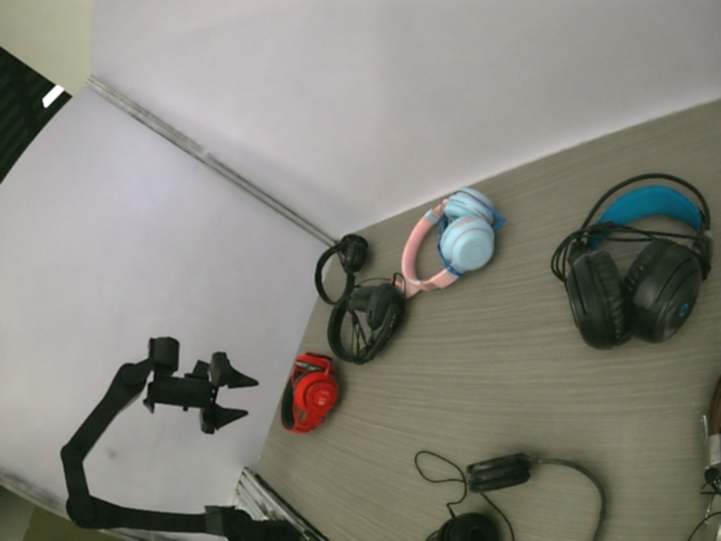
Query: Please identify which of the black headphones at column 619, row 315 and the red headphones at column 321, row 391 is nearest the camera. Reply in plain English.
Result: Going with the black headphones.
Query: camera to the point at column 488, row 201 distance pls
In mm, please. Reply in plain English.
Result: Roughly 479 mm from the viewpoint.
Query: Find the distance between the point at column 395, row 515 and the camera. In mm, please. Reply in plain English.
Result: 354 mm from the camera.
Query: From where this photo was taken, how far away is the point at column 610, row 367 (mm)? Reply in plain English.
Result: 258 mm or so.
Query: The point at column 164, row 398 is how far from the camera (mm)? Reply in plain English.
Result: That's 464 mm.
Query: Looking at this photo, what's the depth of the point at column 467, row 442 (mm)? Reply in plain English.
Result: Depth: 348 mm.
